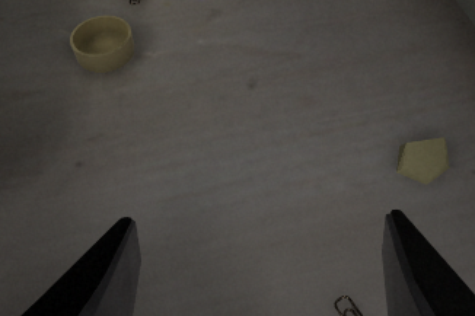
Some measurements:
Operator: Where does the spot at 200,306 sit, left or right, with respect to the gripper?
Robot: left
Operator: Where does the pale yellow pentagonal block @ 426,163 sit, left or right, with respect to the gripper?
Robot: right
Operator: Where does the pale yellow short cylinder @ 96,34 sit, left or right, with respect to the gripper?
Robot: left
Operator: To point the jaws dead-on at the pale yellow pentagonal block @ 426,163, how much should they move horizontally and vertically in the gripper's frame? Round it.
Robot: right by 7 cm, down by 7 cm
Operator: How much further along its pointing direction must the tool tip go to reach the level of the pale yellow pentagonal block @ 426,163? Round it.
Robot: 13 cm
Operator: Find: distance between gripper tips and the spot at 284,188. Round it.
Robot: 15 cm
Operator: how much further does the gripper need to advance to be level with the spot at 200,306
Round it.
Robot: 7 cm
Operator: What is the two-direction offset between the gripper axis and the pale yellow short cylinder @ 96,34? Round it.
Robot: left by 10 cm, down by 5 cm
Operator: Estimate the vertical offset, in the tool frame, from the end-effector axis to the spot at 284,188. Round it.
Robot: down by 8 cm
